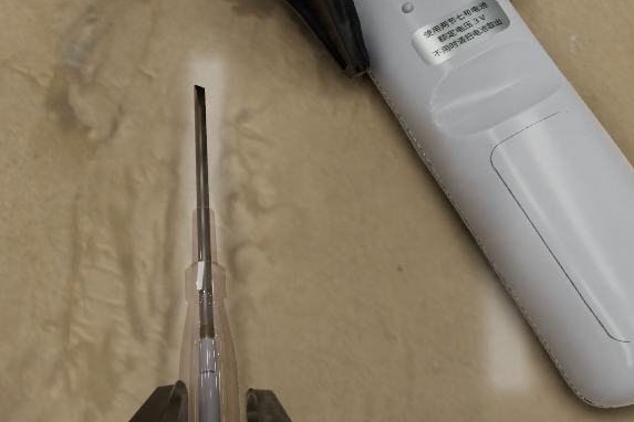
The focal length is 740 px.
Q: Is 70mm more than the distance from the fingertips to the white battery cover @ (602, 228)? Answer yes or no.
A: no
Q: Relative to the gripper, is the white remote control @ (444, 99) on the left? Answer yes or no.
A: no
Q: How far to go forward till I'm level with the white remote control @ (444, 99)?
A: 0.089m
